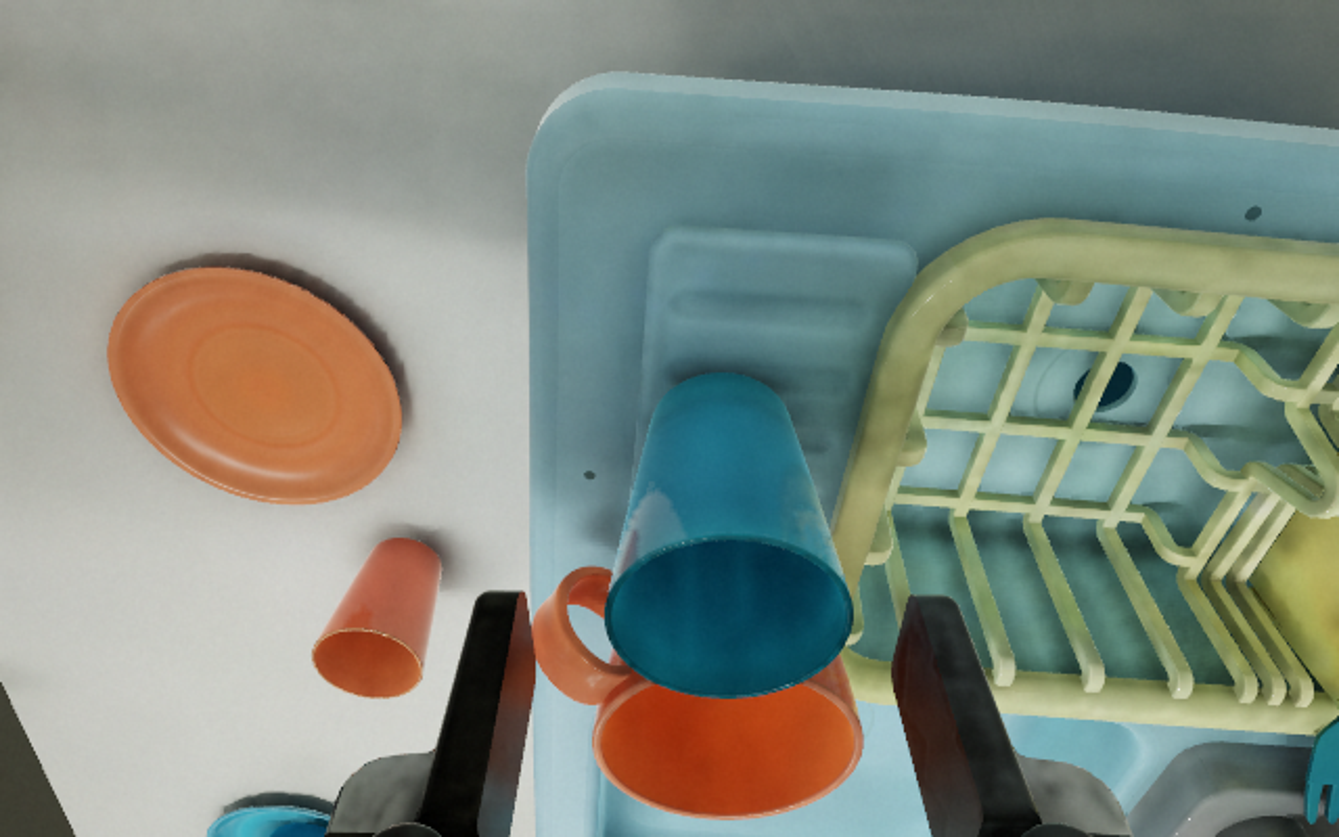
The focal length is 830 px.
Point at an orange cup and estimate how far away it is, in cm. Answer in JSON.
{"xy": [381, 639], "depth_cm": 34.0}
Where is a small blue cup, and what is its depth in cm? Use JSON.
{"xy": [727, 618], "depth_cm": 16.0}
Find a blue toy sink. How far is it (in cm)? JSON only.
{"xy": [793, 296], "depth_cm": 16.1}
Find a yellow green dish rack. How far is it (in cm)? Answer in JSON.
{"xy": [1227, 260], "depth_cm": 14.8}
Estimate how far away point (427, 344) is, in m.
0.29
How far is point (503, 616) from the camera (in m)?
0.12
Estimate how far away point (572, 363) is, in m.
0.17
